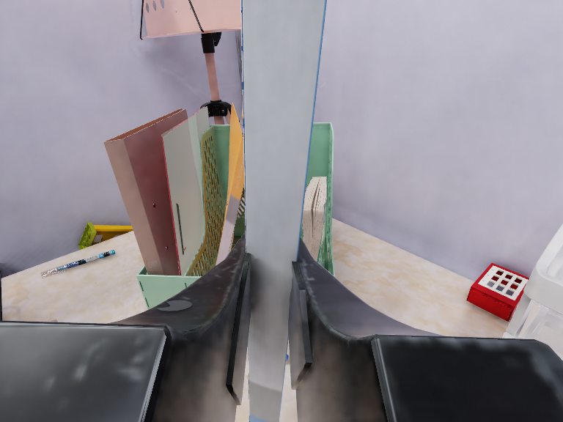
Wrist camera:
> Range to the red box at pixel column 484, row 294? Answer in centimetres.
50.0
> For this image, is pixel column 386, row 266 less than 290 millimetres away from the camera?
No
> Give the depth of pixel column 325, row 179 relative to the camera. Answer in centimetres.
52.0
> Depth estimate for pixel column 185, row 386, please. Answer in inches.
1.6
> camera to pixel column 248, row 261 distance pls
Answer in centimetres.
10.5
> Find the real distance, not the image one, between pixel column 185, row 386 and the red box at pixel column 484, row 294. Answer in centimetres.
59.2
